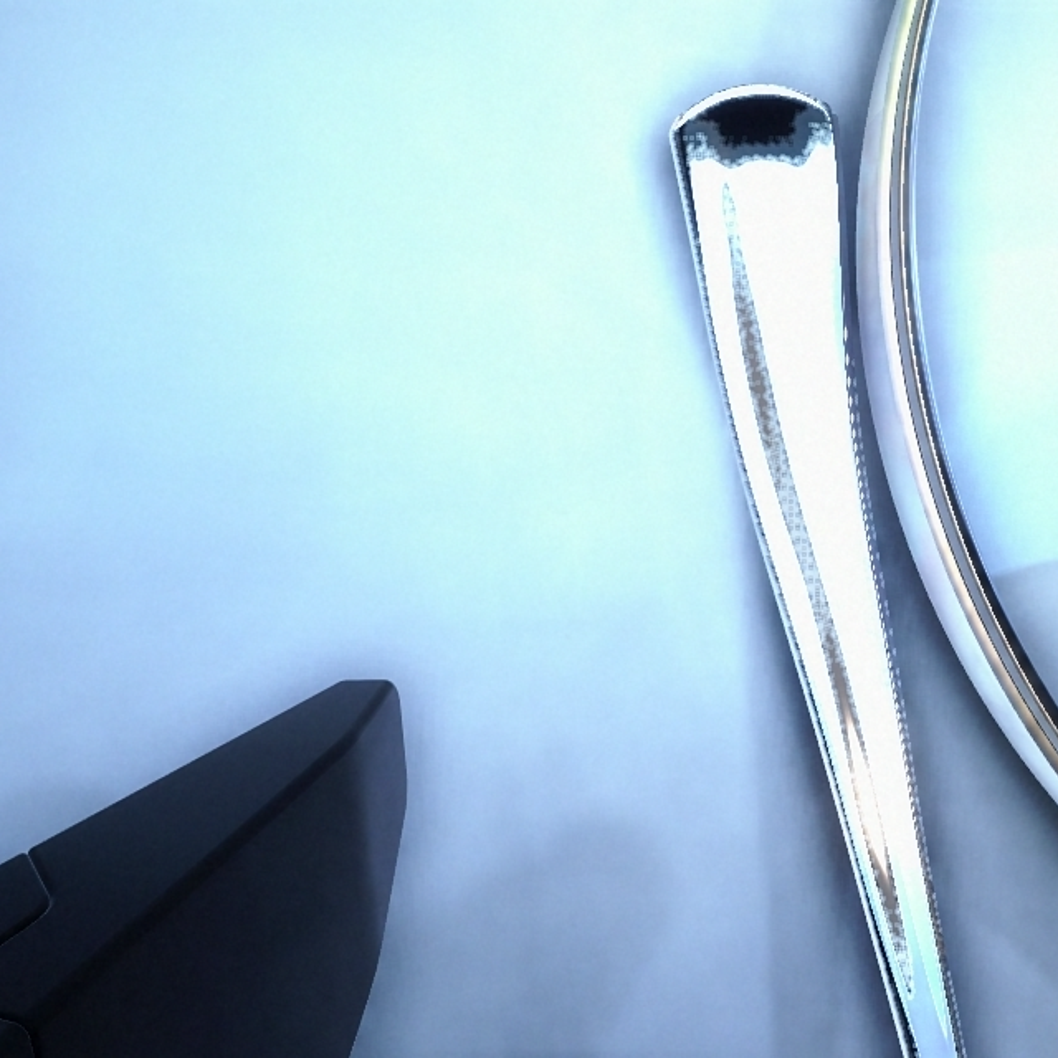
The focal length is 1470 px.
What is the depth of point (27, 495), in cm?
12.9
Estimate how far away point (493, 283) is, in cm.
14.0
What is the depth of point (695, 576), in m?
0.142
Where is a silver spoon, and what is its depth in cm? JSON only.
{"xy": [728, 162], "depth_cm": 14.1}
